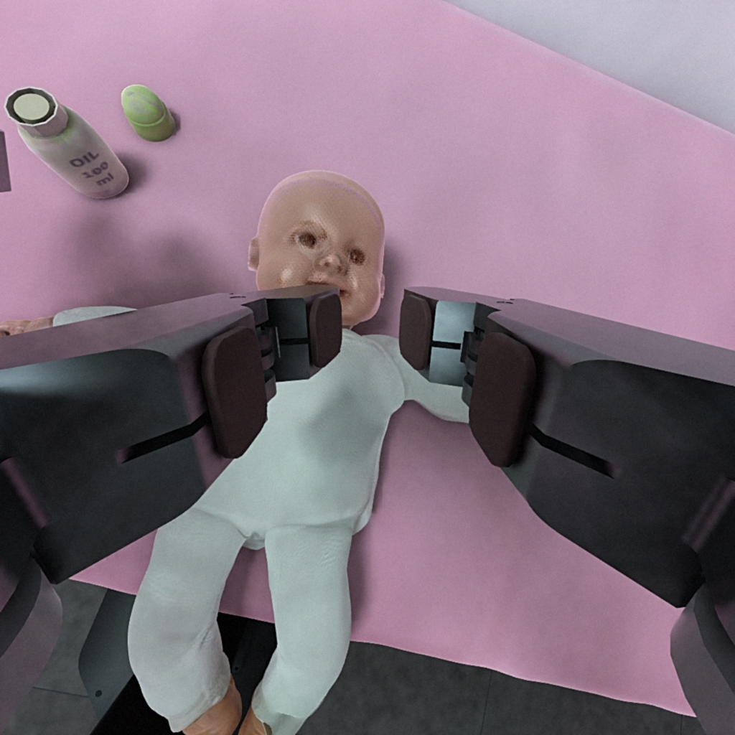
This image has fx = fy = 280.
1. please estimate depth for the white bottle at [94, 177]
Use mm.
272 millimetres
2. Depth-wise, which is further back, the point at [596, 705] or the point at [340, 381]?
The point at [596, 705]
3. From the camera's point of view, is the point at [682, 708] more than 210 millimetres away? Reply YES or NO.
YES
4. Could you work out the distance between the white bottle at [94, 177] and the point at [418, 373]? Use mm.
364 millimetres
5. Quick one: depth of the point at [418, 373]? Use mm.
273 millimetres
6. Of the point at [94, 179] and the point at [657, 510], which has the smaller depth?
The point at [657, 510]
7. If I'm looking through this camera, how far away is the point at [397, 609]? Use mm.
280 millimetres
